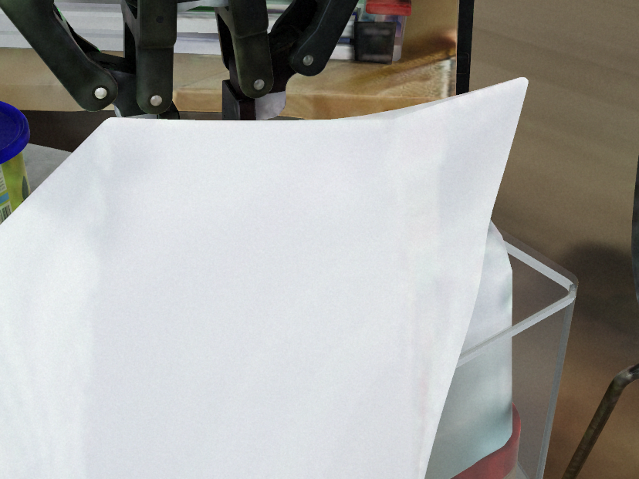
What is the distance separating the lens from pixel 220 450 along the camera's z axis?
24.7cm

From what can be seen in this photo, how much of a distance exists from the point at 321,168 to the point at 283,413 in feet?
0.22

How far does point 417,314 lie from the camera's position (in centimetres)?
26.8

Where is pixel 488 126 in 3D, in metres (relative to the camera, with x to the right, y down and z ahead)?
(0.045, -0.030, 0.262)

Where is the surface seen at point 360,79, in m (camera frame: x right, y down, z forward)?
(0.035, -0.138, 0.857)

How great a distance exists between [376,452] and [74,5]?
2.408ft

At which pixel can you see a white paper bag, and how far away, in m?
(352,253), 0.243 m

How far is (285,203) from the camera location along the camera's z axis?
228mm

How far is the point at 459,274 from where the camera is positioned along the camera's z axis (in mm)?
291

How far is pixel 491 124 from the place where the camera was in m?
0.26

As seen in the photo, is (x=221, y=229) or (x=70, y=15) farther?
(x=70, y=15)

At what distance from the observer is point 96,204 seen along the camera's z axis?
208 millimetres

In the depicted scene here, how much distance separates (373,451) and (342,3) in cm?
15.5

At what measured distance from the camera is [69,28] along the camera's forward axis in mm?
327

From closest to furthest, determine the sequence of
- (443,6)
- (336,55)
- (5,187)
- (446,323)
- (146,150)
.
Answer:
(146,150), (446,323), (5,187), (336,55), (443,6)

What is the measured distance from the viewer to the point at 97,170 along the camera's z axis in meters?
0.20

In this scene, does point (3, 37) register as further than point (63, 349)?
Yes

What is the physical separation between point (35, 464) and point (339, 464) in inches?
3.22
